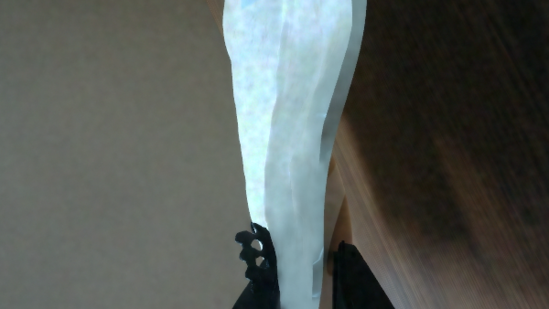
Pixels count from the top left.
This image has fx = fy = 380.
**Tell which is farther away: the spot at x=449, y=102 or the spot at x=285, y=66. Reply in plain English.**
The spot at x=449, y=102 is the more distant one.

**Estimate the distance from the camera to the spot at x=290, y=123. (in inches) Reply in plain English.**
Roughly 3 in from the viewpoint.

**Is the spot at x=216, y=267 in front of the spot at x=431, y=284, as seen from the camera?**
no

